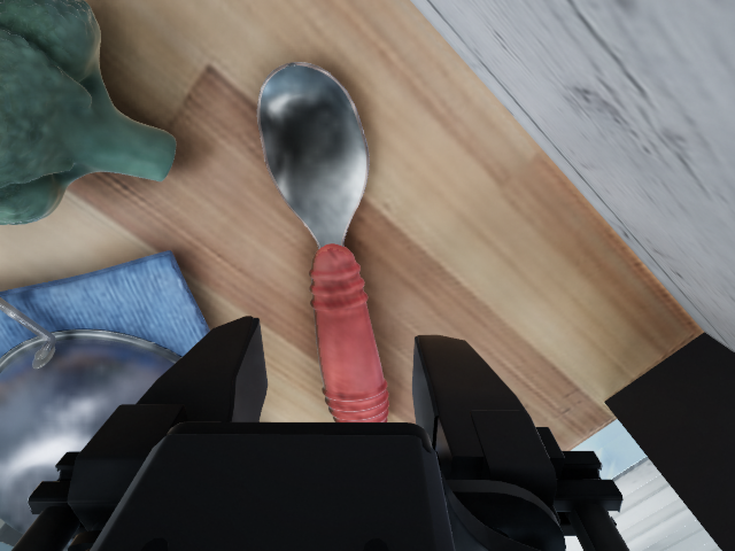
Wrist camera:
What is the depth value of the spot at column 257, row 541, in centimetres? 3.0 centimetres
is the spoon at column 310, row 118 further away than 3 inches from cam Yes
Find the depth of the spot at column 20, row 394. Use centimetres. 12.5 centimetres
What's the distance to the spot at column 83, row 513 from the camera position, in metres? 0.063 metres
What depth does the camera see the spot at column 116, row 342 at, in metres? 0.138 metres
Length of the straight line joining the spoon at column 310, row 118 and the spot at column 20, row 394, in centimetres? 12.4 centimetres
